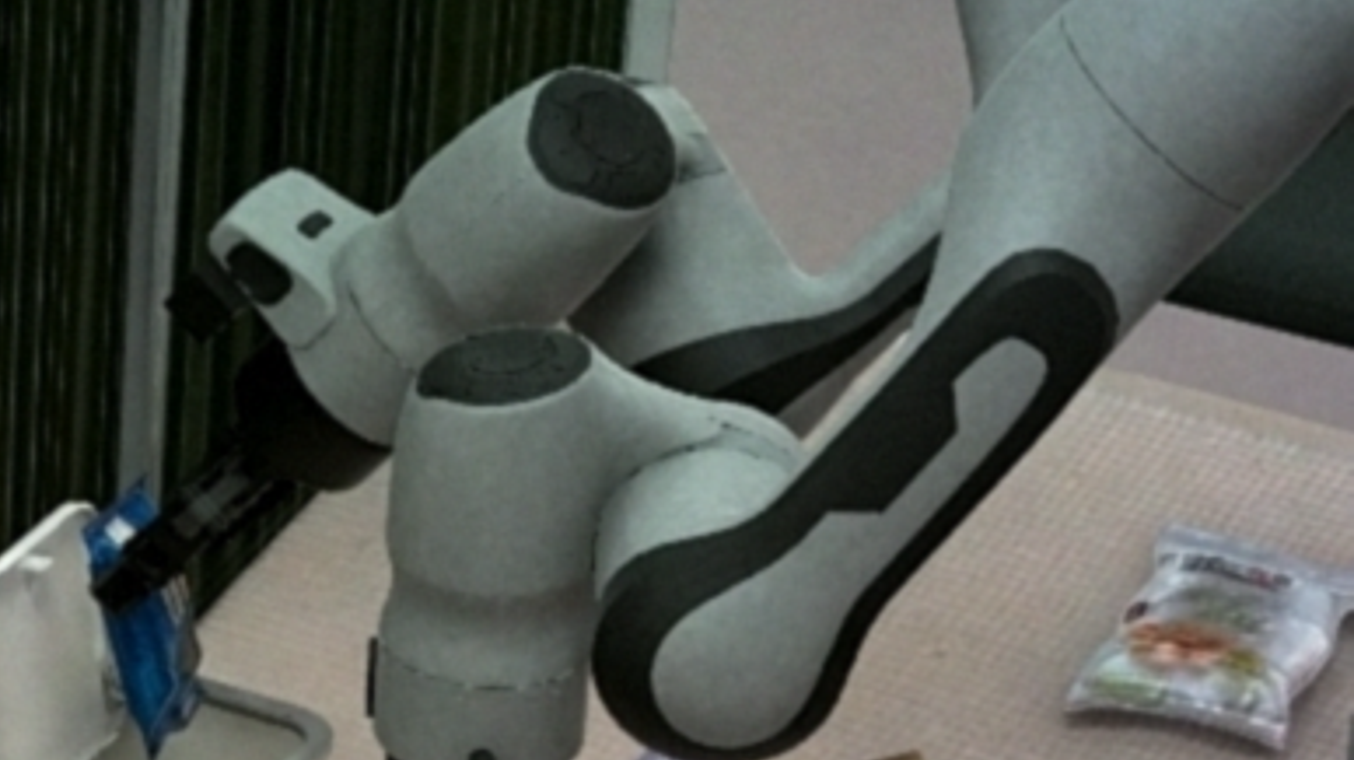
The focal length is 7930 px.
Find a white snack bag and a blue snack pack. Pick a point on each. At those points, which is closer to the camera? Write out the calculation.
White snack bag: at (1275, 614), depth ~ 402.2 cm
Blue snack pack: at (162, 670), depth ~ 351.8 cm
Depths: 351.8 < 402.2
Closer to the camera: blue snack pack
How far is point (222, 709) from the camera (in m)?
3.619
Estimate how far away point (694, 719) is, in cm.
312.8
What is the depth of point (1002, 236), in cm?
309.6
